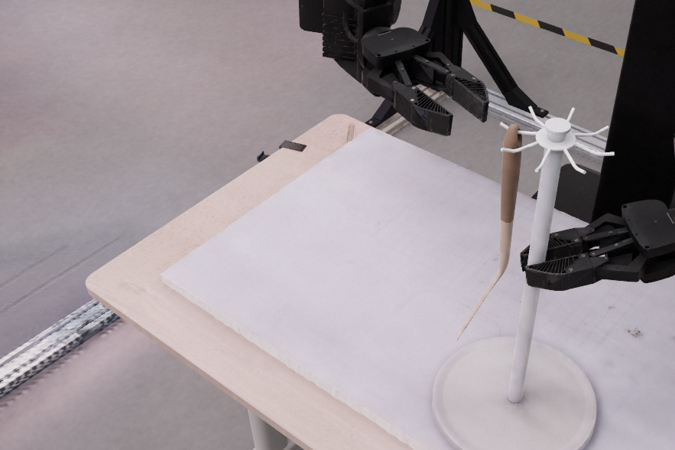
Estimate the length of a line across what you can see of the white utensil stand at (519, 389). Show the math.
Real size: about 20.8 cm
Opposite edges: (471, 343), (582, 449)
Size in pixels = sqrt((582 - 471)^2 + (449 - 343)^2) = 153 px
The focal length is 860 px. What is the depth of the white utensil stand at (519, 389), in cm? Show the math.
Depth = focal length * real size / size in pixels = 860 * 20.8 / 153 = 116.9 cm
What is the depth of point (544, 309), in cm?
123.7
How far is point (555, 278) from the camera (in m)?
0.92
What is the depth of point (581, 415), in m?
1.08
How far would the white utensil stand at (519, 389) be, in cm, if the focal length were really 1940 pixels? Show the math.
Depth = focal length * real size / size in pixels = 1940 * 20.8 / 153 = 263.7 cm
